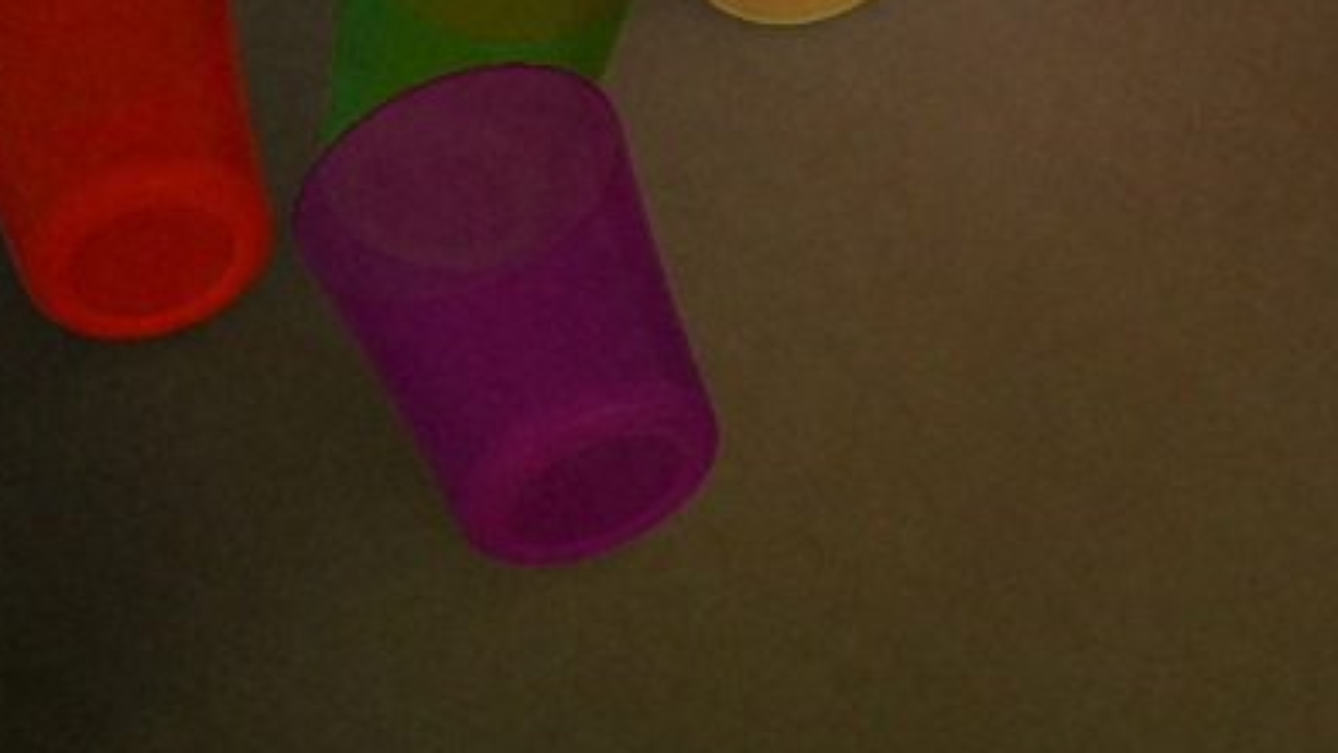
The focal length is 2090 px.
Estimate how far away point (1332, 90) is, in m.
0.510
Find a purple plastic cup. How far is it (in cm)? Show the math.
Position in the image: (545, 282)
Edge pixels: (423, 82), (581, 557)
Span in pixels = sqrt((581 - 423)**2 + (557 - 82)**2) = 501 px
True span ~ 9.9 cm
Depth = focal length * true span / span in pixels = 2090 * 9.9 / 501 = 41.3 cm
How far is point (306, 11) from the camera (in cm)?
54.8
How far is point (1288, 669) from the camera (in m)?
0.397
